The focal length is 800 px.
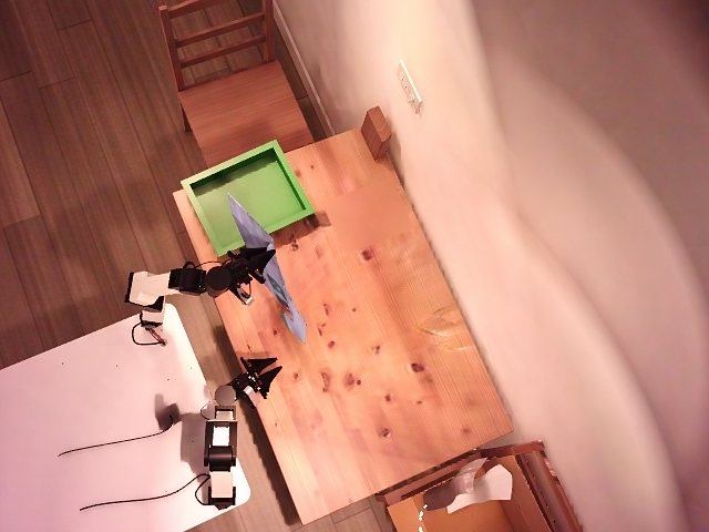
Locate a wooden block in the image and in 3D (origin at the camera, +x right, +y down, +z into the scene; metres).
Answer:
[378,125], at (0.080, -0.472, 2.704)

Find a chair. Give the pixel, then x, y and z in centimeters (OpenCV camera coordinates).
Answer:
(257,116), at (-38.3, -58.8, 317.4)

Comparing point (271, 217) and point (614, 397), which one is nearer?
point (614, 397)

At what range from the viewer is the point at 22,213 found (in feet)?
11.224

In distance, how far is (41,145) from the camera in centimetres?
350.9

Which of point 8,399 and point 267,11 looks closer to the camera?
point 8,399

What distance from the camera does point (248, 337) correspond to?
2.635 metres

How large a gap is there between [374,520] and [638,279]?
6.452 feet

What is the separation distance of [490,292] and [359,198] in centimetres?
62.1

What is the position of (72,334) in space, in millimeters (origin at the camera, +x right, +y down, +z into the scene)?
(-1161, 280, 3309)

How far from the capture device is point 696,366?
1.531m

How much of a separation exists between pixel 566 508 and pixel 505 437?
16.78 inches

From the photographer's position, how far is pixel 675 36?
125.0 cm

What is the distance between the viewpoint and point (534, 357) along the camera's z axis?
7.530 feet

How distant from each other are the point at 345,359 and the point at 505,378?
1.723 feet

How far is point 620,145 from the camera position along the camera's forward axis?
1.499 m

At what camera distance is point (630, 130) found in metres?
1.452

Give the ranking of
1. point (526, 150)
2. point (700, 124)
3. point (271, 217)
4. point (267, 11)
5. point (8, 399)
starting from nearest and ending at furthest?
point (700, 124) → point (526, 150) → point (8, 399) → point (271, 217) → point (267, 11)

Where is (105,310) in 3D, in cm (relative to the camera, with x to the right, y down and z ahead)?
(-103.6, 18.7, 334.8)
